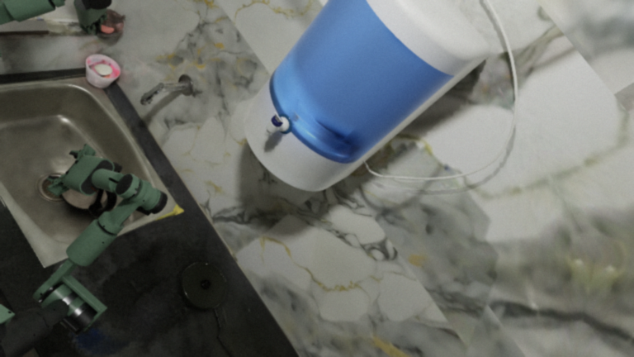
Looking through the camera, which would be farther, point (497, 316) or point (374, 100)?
point (497, 316)

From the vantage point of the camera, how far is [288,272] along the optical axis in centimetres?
140.6

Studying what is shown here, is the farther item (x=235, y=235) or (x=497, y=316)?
(x=235, y=235)

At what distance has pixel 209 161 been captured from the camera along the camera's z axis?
1466mm

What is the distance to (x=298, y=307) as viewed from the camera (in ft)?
4.686

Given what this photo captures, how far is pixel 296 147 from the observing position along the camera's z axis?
3.038ft

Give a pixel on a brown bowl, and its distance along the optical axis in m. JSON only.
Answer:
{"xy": [113, 18], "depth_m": 1.461}

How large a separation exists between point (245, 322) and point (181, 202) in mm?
479

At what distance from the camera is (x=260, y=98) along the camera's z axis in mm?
979

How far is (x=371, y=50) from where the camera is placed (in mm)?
756

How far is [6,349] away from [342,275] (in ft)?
2.703

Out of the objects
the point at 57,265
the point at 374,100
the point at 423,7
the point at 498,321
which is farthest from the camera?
the point at 57,265

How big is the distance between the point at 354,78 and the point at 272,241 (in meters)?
0.764

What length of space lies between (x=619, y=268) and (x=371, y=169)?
577 mm

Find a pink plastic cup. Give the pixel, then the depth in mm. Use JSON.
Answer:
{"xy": [92, 78], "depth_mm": 1516}

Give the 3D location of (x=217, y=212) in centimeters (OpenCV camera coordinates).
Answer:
(-35.7, 12.3, 152.1)

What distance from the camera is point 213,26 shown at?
4.198ft

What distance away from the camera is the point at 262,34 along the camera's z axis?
46.72 inches

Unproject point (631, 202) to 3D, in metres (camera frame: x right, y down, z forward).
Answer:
(0.609, 0.046, 0.821)
